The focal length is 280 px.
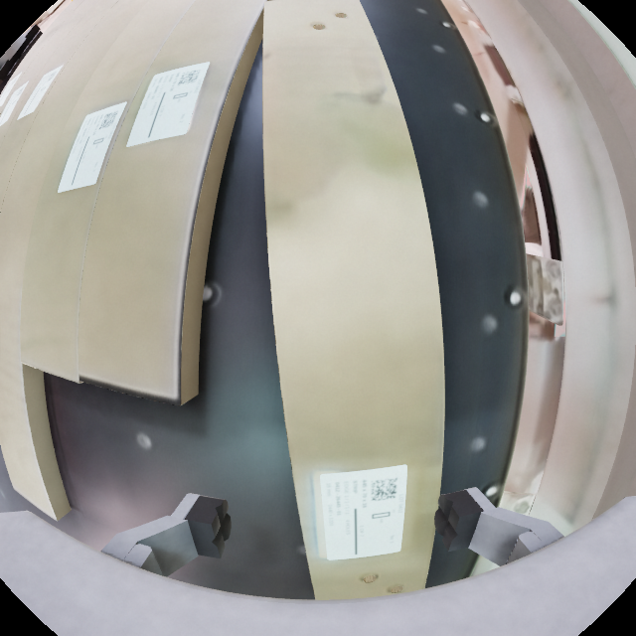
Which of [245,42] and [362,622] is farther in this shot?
[245,42]

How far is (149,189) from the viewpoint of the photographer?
113 millimetres

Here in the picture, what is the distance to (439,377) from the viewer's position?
0.11 metres

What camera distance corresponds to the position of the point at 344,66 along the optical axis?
11.3 cm

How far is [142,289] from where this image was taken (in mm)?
113

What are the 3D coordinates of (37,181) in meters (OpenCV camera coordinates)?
(-0.200, -0.097, 0.112)

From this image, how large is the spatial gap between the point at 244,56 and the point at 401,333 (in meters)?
0.18

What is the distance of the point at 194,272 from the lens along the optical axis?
120mm

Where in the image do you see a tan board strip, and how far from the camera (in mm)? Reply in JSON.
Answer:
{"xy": [327, 235], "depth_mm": 113}

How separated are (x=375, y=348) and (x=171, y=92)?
0.591 ft

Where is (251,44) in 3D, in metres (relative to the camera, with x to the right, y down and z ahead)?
(-0.043, -0.179, 0.119)

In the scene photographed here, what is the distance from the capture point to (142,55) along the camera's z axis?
0.368 feet

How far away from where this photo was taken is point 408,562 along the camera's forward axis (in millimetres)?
114

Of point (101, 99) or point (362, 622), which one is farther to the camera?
point (101, 99)

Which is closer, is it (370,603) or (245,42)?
(370,603)

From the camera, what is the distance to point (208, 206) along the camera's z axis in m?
0.12

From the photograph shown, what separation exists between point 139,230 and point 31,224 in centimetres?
11.0

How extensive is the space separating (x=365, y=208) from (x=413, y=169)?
3.2 centimetres
